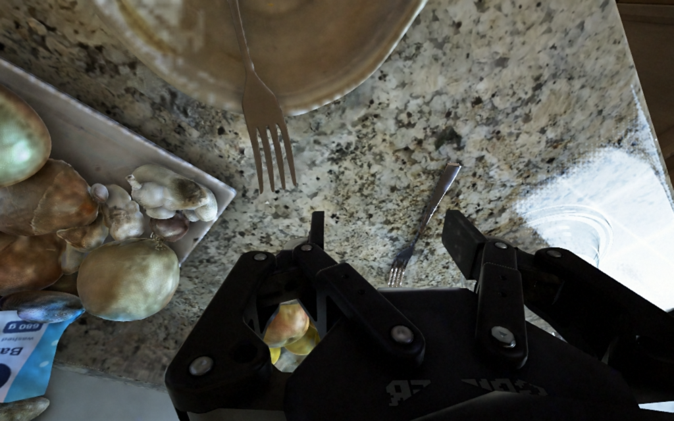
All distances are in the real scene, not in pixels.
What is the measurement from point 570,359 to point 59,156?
0.402 metres

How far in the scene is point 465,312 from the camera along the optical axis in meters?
0.087

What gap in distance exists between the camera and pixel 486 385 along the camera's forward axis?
0.216 feet

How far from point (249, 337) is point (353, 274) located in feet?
0.120

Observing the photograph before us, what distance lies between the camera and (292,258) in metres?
0.119

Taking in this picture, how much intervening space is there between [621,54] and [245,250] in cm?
44.9

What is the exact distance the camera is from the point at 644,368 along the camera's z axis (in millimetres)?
72

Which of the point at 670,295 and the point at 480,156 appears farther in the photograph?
the point at 670,295

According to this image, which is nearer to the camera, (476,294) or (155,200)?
(476,294)

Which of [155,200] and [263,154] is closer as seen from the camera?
[155,200]

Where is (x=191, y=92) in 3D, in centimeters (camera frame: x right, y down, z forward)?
(-9.0, -7.3, 17.6)

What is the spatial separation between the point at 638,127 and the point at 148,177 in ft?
1.666

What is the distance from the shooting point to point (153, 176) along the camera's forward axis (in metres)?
0.262

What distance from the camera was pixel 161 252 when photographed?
302 millimetres

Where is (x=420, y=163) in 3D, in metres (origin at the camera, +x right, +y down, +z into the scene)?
(0.093, -0.053, 0.316)

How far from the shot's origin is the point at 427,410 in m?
0.061

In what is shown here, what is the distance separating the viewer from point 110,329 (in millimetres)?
385
